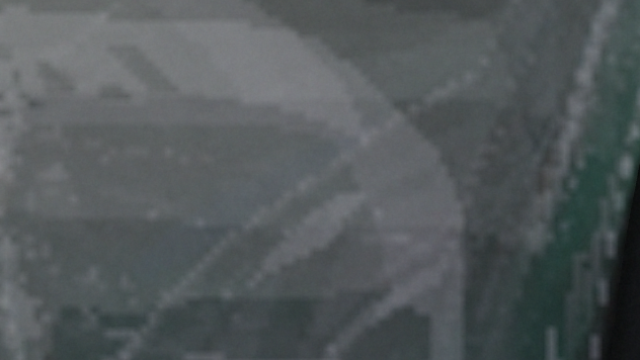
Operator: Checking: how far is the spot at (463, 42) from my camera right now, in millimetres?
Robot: 36
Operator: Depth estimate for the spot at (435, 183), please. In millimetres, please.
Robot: 39
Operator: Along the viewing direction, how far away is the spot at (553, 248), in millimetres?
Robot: 43
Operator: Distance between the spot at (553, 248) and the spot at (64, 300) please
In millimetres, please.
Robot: 22
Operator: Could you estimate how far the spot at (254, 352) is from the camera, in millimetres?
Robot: 42
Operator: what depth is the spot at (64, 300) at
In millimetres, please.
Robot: 41
